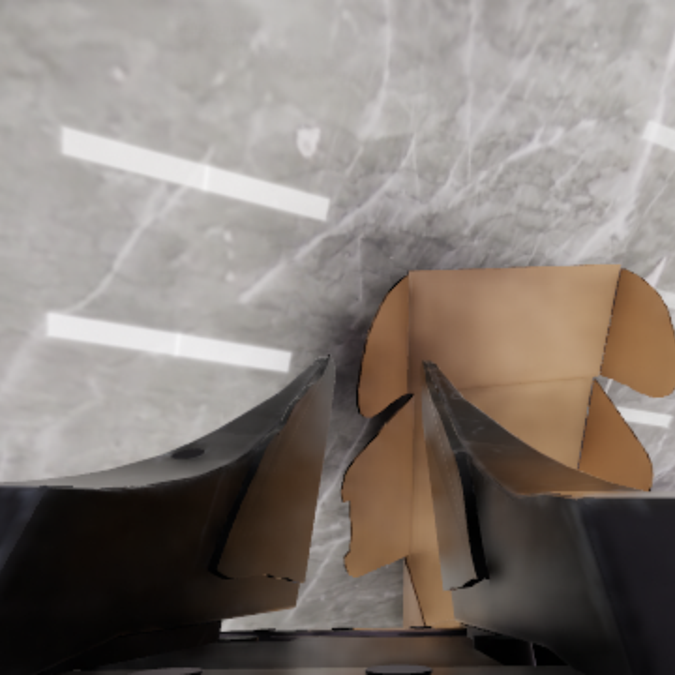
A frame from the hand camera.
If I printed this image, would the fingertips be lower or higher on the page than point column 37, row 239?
Lower.
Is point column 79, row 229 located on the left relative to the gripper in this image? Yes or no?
Yes.
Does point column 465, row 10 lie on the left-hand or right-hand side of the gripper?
Right.
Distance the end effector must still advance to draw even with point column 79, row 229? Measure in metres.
0.037m.
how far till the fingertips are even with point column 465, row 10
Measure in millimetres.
104mm.
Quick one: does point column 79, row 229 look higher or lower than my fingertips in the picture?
Higher.
